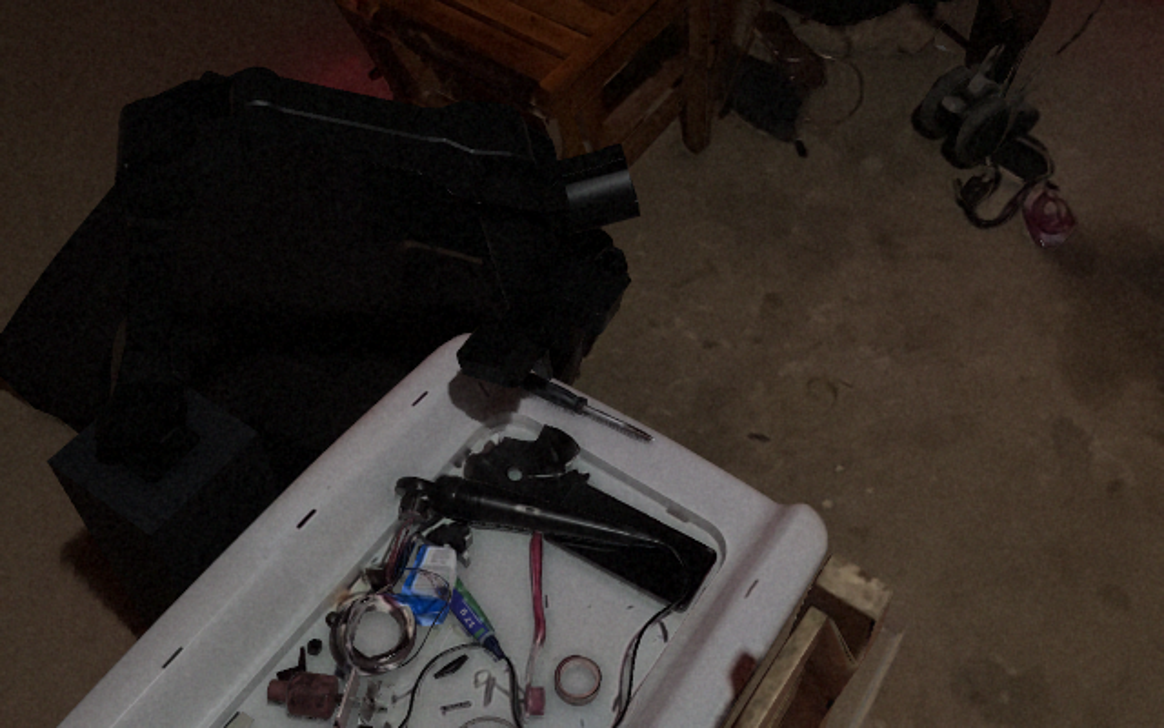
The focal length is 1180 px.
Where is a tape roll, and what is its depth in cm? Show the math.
Pixel: (566, 697)
Edge pixels: (578, 655), (578, 705)
Apparent span = 705 − 655 = 50 px
Actual span ≈ 4.1 cm
Depth = focal length × actual span / apparent span = 1180 × 4.1 / 50 = 96.8 cm
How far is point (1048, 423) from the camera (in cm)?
175.8
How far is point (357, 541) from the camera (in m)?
1.062
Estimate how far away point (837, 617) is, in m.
0.695
